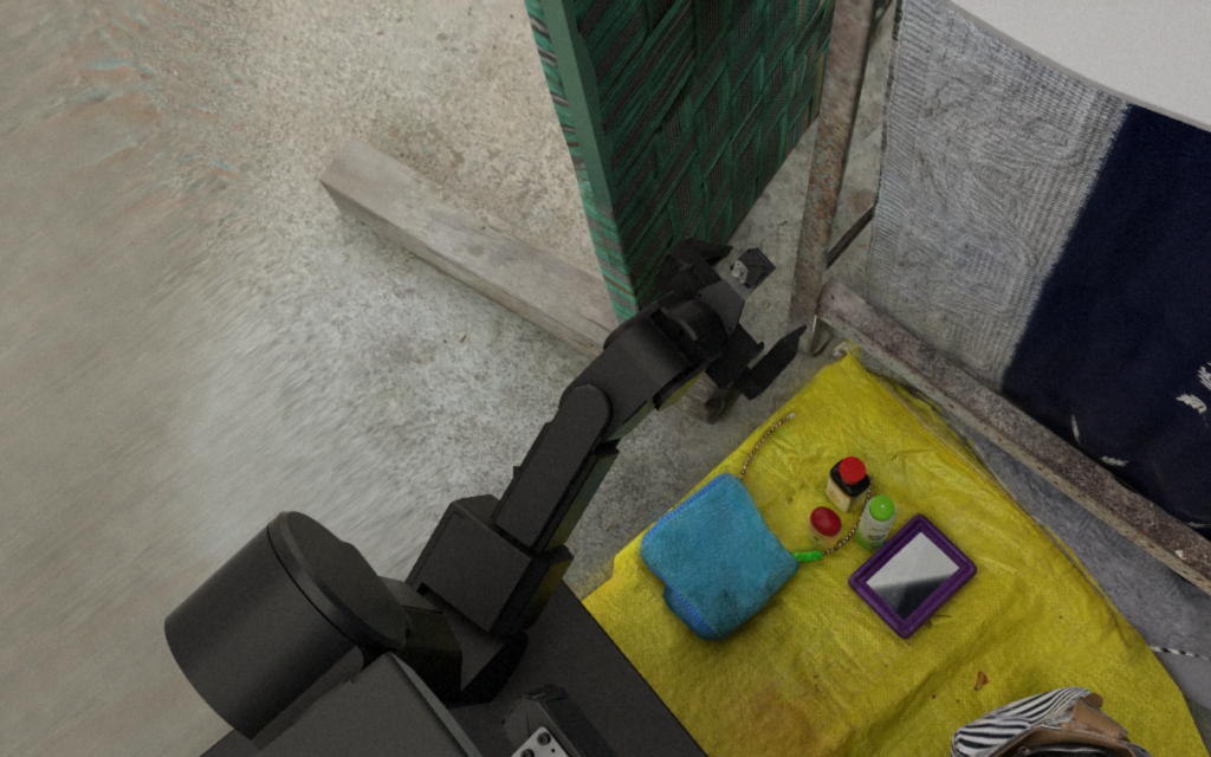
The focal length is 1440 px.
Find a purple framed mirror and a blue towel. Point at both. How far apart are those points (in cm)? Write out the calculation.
Purple framed mirror: at (924, 570), depth ~ 159.6 cm
Blue towel: at (726, 555), depth ~ 158.7 cm
Difference across the image ~ 22.1 cm
Depth difference = 159.6 - 158.7 = 0.9 cm
Total distance = sqrt(difference across the image**2 + depth difference**2) = sqrt(22.1**2 + 0.9**2) = 22.1 cm
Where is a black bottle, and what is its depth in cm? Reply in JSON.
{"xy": [837, 493], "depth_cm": 159.1}
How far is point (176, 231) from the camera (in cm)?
182.9
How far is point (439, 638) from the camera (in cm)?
110.8
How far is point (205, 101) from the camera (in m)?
1.893
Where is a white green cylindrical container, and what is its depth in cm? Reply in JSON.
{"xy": [869, 530], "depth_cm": 154.1}
